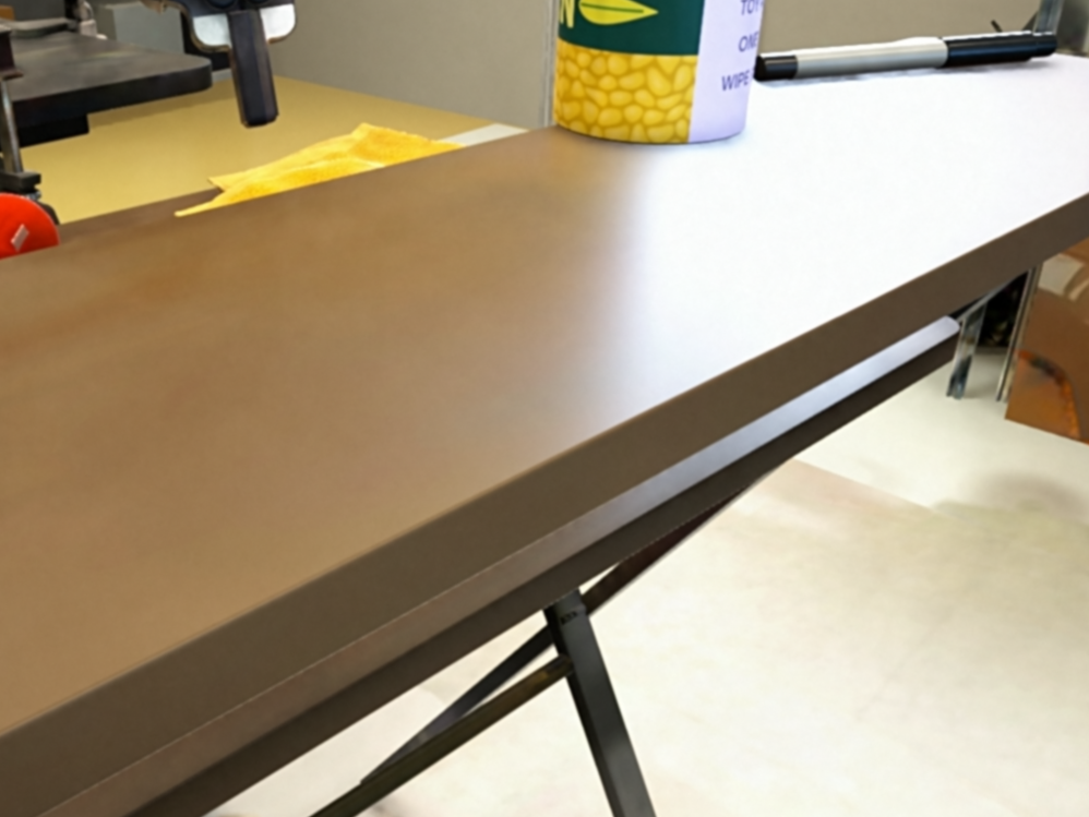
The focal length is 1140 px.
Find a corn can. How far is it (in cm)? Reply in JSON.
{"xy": [629, 36], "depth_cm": 34.4}
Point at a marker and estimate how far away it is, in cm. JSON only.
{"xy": [905, 57], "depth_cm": 44.5}
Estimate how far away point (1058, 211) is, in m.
0.304
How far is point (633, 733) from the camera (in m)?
1.293
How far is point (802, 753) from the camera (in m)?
1.264
